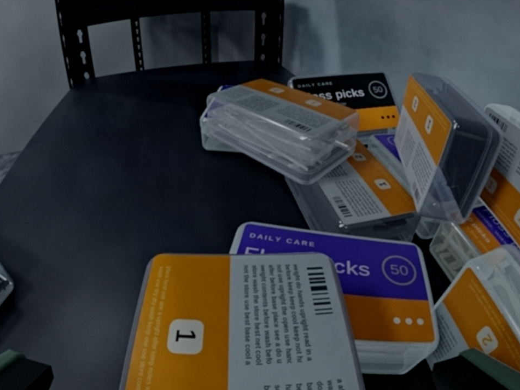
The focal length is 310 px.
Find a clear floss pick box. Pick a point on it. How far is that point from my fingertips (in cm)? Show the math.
Where the fingertips would meet: at (243, 389), depth ≈ 5.9 cm
Clear floss pick box: at (275, 122), depth ≈ 15.9 cm
Forward = object depth - fingertip depth = 15.9 - 5.9 = 10.0 cm
Right of the fingertips ≈ 1.9 cm
Down from the fingertips ≈ -7.8 cm
Straight-line distance = √(forward² + right² + down²) = √(10.0² + 1.9² + (-7.8)²) = 12.8 cm
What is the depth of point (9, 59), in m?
1.149
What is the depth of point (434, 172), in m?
0.120
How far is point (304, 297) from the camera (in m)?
0.073
